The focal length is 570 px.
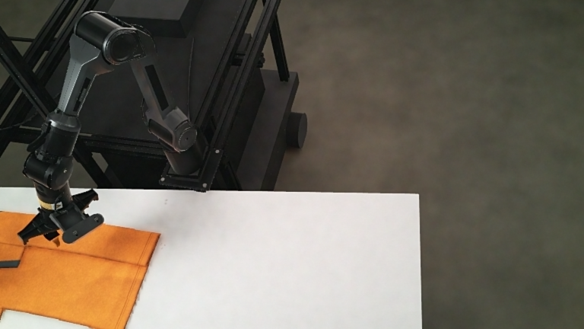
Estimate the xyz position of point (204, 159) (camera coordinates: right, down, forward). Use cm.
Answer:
(-20.0, -1.1, 130.5)

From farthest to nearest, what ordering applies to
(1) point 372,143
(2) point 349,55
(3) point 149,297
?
1. (2) point 349,55
2. (1) point 372,143
3. (3) point 149,297

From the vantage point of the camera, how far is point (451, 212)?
2014 mm

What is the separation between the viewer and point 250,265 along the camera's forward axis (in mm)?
1183

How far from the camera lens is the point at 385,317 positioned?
3.550 feet

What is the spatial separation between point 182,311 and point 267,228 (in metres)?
0.241

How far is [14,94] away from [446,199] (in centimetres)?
143.9

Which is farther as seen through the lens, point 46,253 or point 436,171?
point 436,171

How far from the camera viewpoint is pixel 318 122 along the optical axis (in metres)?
2.330

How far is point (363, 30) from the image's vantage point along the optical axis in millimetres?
2602

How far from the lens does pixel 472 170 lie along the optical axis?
6.890 feet

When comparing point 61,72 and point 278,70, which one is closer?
point 61,72

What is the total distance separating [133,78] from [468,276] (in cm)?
121.7

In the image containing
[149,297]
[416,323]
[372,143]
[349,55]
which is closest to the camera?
[416,323]

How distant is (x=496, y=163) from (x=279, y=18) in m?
1.236

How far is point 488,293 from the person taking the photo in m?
1.831

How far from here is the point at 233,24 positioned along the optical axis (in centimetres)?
160.3

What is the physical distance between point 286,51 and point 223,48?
1070mm

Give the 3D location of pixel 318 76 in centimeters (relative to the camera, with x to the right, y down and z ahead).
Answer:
(11.7, -38.0, 247.5)

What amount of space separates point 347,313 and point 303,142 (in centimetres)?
122.9

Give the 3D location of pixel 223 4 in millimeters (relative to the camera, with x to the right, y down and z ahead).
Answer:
(-204, -475, 1699)

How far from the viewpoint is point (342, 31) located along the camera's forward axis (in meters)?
2.615

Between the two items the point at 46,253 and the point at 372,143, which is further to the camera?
the point at 372,143
